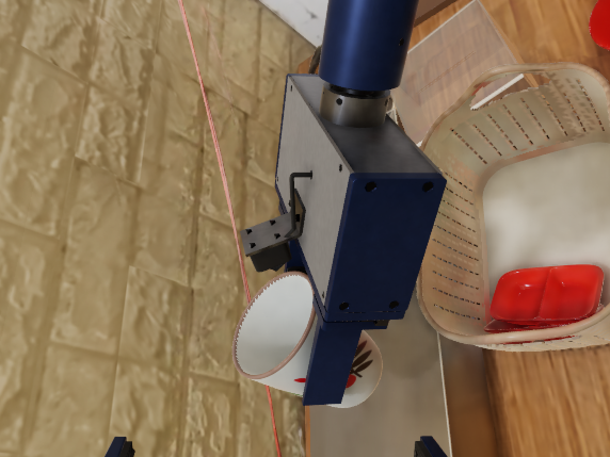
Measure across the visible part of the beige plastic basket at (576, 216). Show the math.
True size ≈ 24.9 cm
Opposite edges: (513, 63), (542, 350)
Size in pixels = √((542 - 513)² + (350 - 63)²) = 288 px
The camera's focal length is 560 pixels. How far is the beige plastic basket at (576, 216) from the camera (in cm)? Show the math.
Depth = focal length × true size / size in pixels = 560 × 24.9 / 288 = 48.4 cm
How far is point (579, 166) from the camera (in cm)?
51.5
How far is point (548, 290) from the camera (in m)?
0.483
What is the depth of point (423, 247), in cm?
26.8
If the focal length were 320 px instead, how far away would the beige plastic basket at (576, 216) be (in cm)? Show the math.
Depth = focal length × true size / size in pixels = 320 × 24.9 / 288 = 27.7 cm
